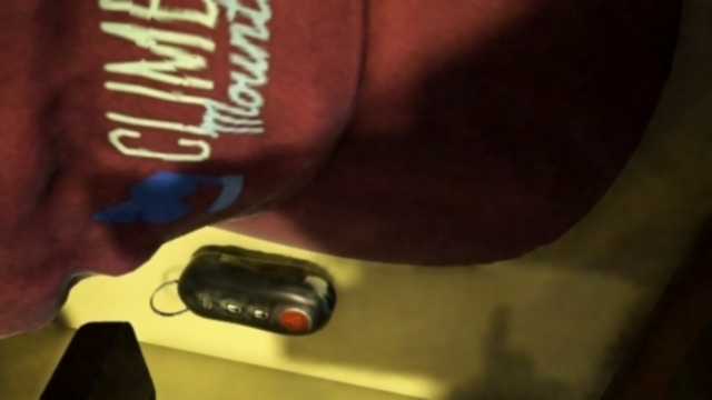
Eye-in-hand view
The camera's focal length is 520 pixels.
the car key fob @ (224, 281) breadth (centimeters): 2.9
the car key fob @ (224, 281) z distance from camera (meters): 0.210
